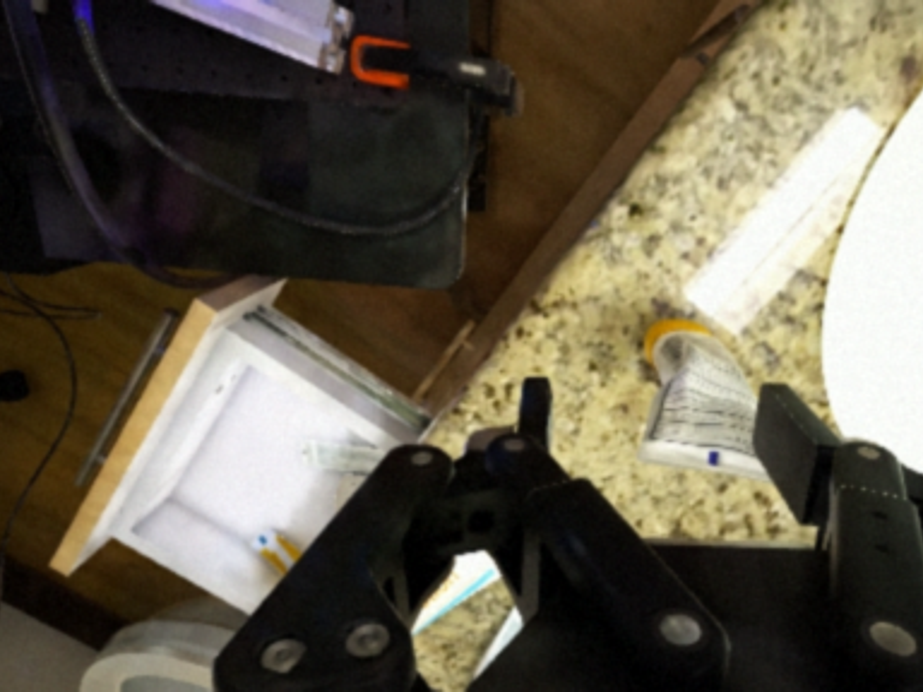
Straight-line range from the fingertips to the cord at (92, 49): 15.8 inches.
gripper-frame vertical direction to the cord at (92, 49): Up.
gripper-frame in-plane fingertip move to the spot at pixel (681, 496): Right: 2.4 inches, down: 6.4 inches.
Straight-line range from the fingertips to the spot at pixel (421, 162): 13.4 inches.
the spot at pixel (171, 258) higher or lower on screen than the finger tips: Higher.
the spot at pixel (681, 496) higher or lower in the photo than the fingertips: Lower.
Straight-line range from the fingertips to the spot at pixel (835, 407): 14.3 inches.
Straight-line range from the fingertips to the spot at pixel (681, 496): 10.0 inches.
